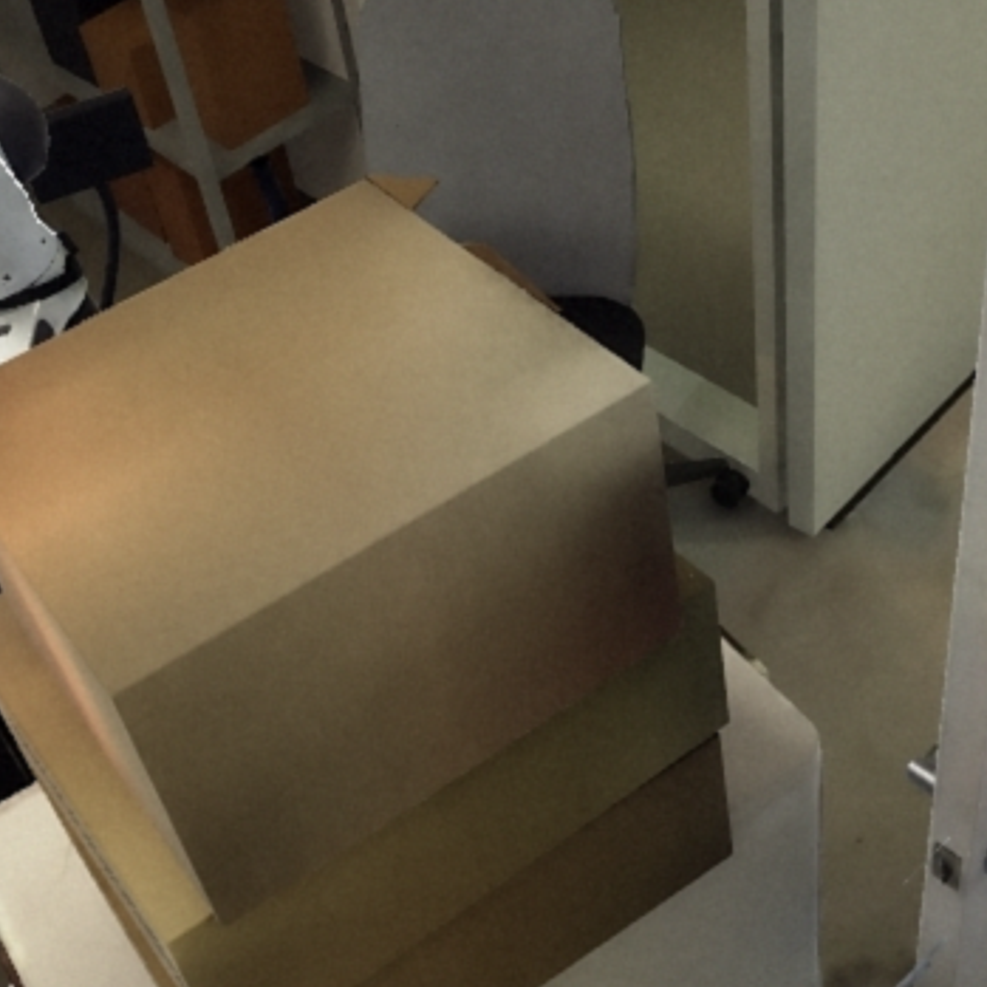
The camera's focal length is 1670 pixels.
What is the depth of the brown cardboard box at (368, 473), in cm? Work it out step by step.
Physical span ~ 27.6 cm
Endpoints: (54, 678), (585, 333)
Span in pixels = sqrt((585 - 54)**2 + (678 - 333)**2) = 633 px
Distance = focal length * physical span / span in pixels = 1670 * 27.6 / 633 = 72.8 cm
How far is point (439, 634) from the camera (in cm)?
69.9
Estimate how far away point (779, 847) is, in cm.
104.4
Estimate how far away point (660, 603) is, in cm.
77.2
